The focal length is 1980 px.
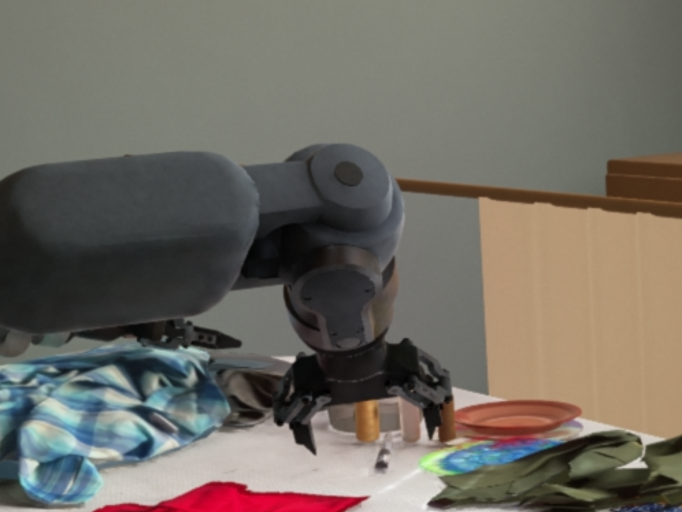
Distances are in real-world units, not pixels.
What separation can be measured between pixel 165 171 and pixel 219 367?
3.855 feet

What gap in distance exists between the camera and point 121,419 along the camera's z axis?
2.138m

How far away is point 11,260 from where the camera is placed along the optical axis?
115.4 cm

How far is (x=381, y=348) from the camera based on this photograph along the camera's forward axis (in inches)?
55.01

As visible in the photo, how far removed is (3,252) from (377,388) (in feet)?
1.226

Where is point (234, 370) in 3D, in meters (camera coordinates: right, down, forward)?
(-0.126, 0.135, 2.351)

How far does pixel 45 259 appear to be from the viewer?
1.154 meters

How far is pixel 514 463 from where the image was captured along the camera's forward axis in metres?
1.939

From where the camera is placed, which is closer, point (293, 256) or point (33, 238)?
point (33, 238)

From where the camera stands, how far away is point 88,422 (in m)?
2.124

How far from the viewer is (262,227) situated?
1228mm

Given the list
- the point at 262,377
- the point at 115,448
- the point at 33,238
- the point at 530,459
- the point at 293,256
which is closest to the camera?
the point at 33,238

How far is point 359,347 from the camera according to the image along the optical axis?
1.350 m

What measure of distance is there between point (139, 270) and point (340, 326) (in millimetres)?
157

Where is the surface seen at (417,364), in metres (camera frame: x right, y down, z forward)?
(0.055, 0.079, 1.430)

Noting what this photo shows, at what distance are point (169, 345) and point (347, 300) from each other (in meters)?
0.818

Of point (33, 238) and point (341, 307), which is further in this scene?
point (341, 307)
